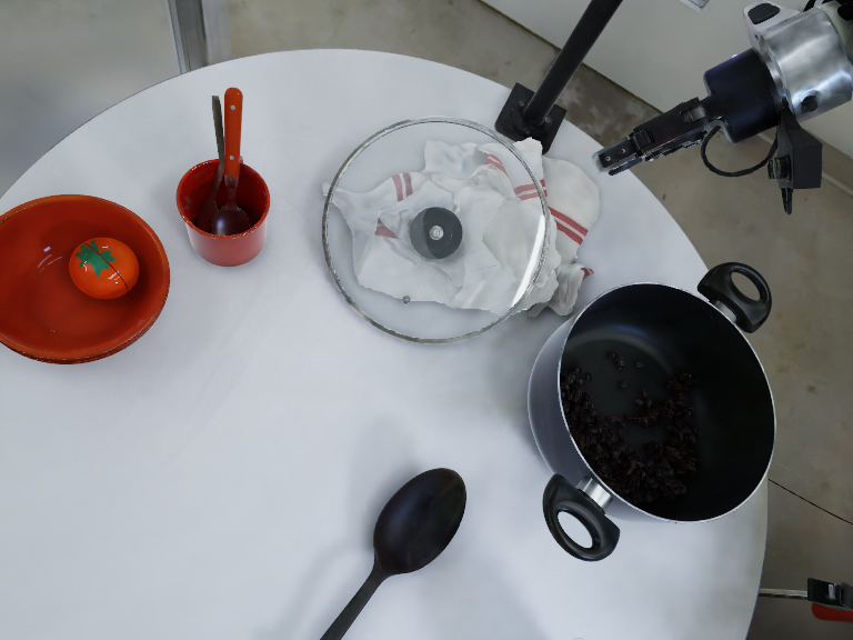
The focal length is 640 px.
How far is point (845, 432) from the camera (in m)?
1.705
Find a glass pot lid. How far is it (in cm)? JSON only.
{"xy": [455, 269], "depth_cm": 71.9}
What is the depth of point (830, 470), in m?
1.655
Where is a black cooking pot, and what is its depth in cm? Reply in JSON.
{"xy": [743, 431], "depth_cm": 70.2}
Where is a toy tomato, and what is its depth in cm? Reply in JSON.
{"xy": [109, 275], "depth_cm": 59.6}
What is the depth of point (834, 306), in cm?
183.7
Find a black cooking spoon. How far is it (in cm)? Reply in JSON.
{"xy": [425, 509], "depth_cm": 64.3}
